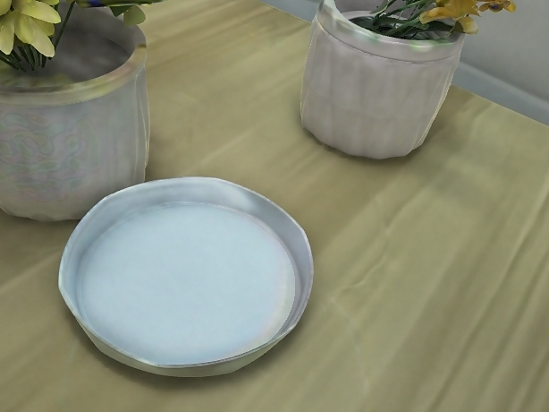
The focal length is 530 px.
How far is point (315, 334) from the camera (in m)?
0.234
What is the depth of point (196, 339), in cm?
22.2
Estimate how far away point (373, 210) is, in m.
0.299
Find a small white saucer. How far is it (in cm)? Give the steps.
Location: (193, 315)
Opposite edges: (59, 276), (312, 276)
Size in the image = 312 - 59 = 253 px
Physical size ≈ 11.0 cm
Depth = focal length × physical size / size in the image = 530 × 11.0 / 253 = 23.0 cm
